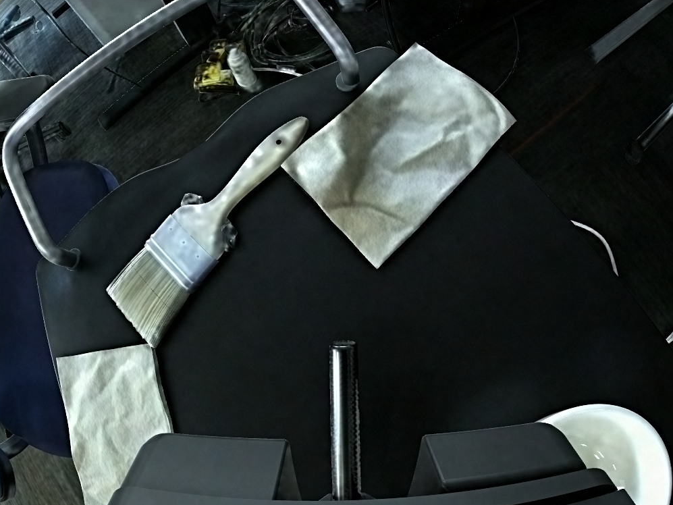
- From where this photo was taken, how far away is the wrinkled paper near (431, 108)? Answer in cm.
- 30.2 cm
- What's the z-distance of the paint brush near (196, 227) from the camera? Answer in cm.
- 30.1 cm
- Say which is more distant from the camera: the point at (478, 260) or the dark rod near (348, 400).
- the point at (478, 260)
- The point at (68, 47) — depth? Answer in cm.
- 137.4 cm
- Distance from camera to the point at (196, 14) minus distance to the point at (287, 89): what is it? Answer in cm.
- 78.0 cm
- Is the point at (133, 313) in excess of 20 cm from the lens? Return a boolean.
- true
